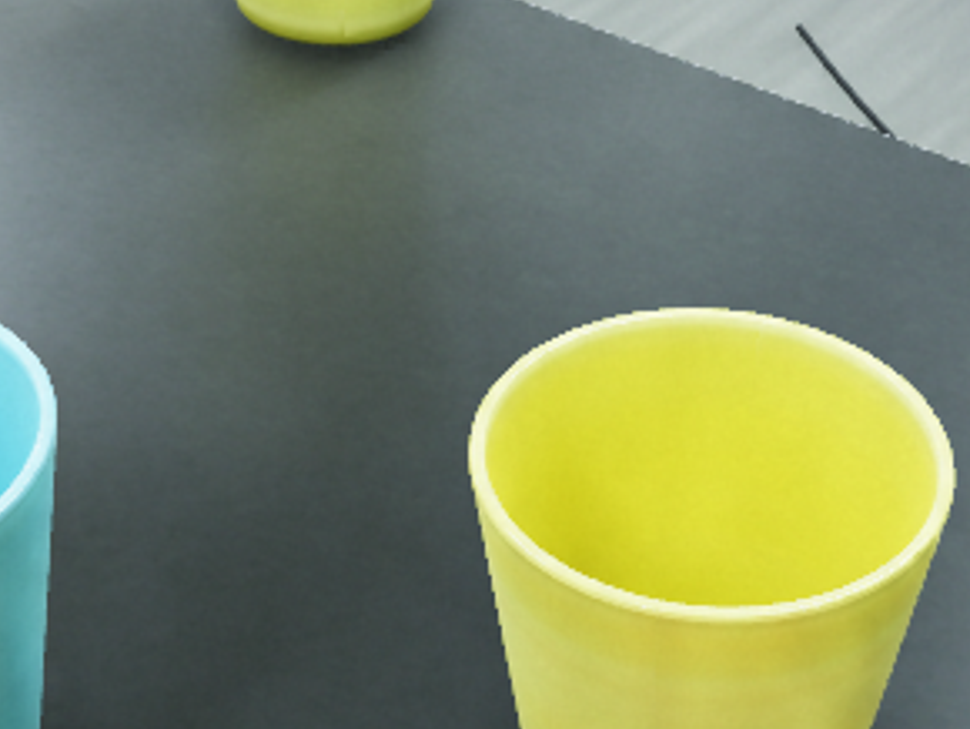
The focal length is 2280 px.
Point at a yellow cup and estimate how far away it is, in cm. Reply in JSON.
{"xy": [740, 463], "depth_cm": 41.1}
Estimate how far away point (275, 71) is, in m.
0.612
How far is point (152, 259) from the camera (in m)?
0.539
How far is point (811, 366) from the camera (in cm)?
39.7
